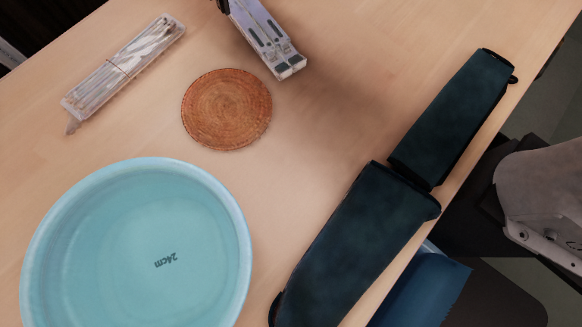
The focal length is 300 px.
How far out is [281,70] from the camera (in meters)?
0.508

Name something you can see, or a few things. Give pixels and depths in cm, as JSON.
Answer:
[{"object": "folded laptop stand", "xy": [280, 59], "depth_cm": 52.8}, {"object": "brown woven round coaster", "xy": [225, 98], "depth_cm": 50.4}]

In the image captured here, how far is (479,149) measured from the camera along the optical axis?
1.651 feet

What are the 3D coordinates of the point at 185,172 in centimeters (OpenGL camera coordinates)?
(-13.5, -1.1, -38.0)

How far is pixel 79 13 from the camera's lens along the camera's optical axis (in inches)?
37.58

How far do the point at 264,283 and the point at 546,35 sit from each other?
700mm

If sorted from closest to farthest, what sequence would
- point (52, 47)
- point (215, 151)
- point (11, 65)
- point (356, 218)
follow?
point (356, 218), point (215, 151), point (52, 47), point (11, 65)

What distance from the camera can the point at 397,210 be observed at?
1.437 ft

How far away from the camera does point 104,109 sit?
496 mm

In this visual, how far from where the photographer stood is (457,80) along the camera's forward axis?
1.689 ft

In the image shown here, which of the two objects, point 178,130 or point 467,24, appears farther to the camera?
point 467,24

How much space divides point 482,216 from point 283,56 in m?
0.439

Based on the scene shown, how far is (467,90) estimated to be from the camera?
50.9 cm

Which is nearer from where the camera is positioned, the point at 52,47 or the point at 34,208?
the point at 34,208

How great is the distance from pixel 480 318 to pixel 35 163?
115.4cm

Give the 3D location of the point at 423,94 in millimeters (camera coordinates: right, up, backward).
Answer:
(235, 122, -530)

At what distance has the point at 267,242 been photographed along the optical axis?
443mm

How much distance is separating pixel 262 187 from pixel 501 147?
0.432 m
